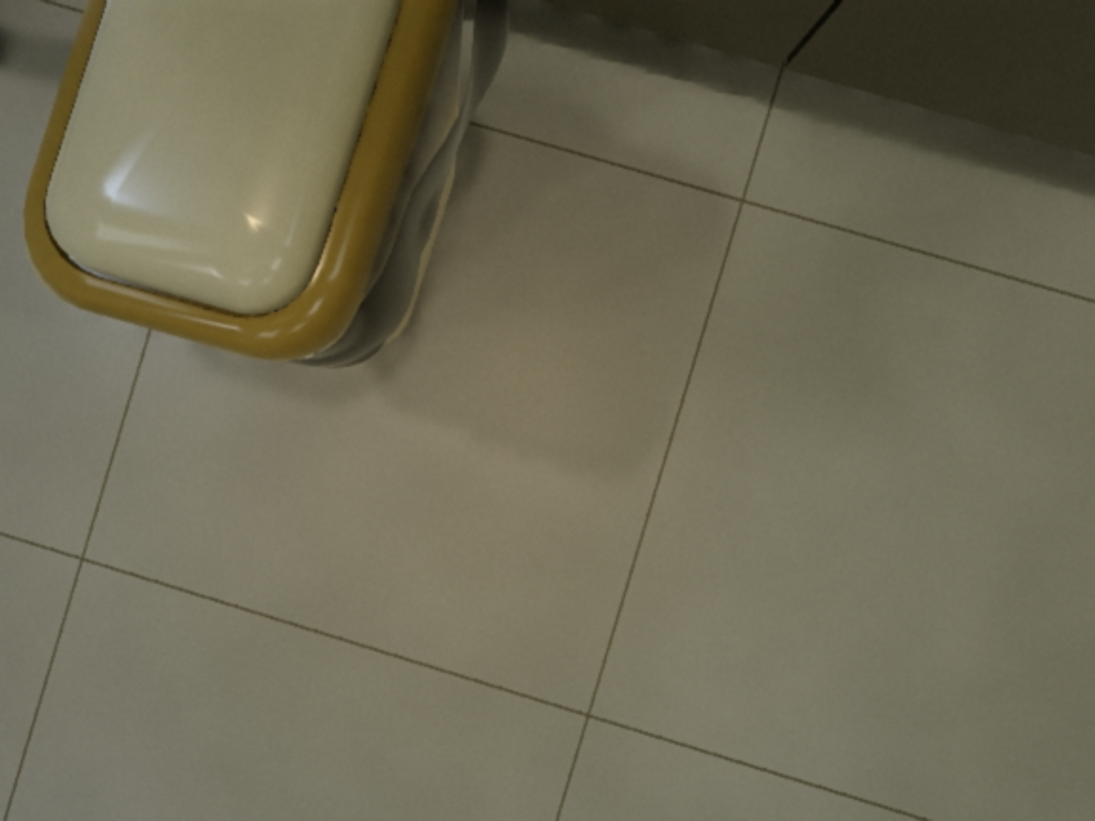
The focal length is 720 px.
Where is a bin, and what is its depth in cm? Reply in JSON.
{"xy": [316, 187], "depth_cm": 37.5}
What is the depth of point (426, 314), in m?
0.81
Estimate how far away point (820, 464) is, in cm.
79.4
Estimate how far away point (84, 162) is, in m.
0.37
